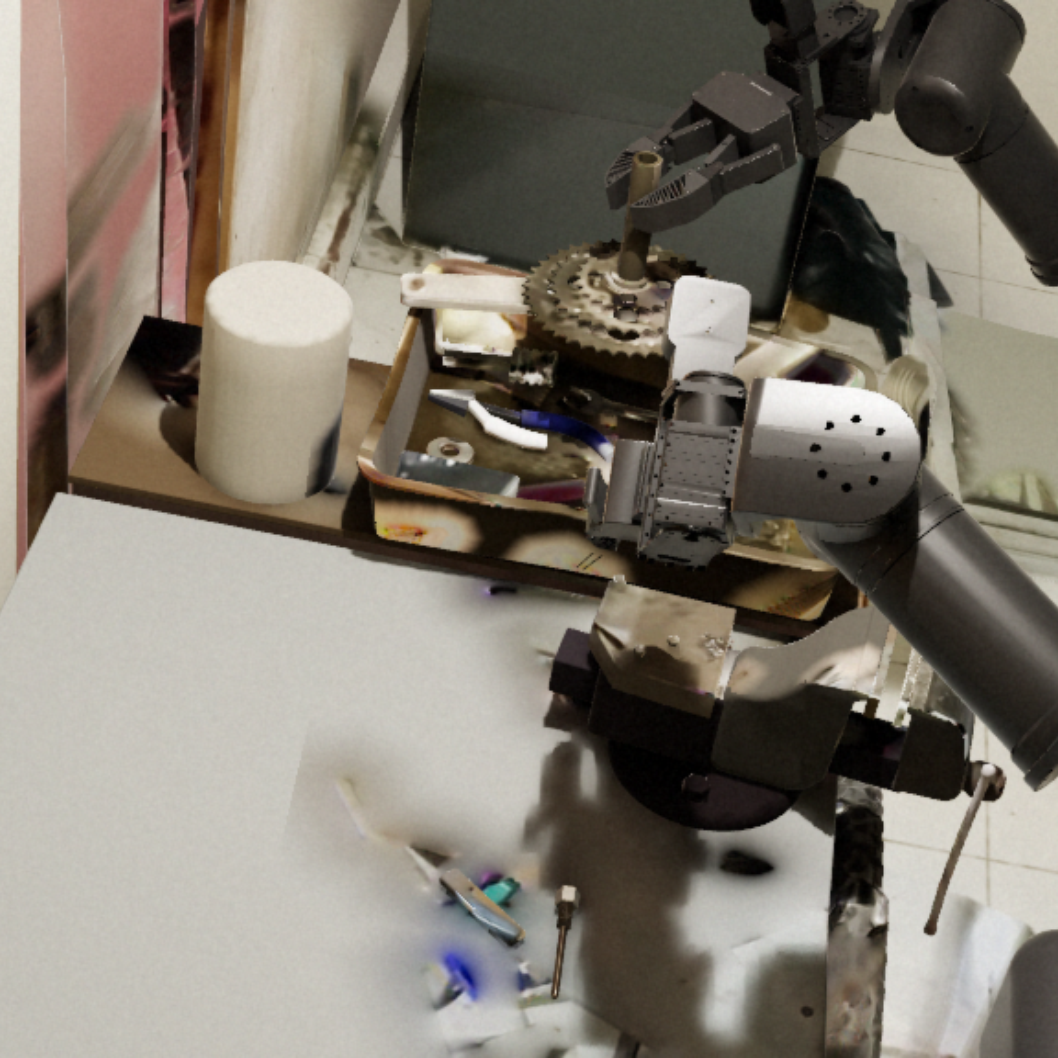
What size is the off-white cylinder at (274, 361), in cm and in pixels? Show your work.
Real size: about 18.6 cm
Endpoints: (266, 502), (281, 260)
Size in the image = sqrt((281 - 266)^2 + (502 - 260)^2) = 242 px
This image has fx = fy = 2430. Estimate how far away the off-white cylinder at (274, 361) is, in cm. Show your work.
Depth = focal length * real size / size in the image = 2430 * 18.6 / 242 = 186.8 cm
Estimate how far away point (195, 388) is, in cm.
196.4
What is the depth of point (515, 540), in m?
1.858
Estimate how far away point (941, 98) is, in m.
1.916
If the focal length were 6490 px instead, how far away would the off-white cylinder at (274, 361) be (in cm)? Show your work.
Depth = focal length * real size / size in the image = 6490 * 18.6 / 242 = 498.8 cm
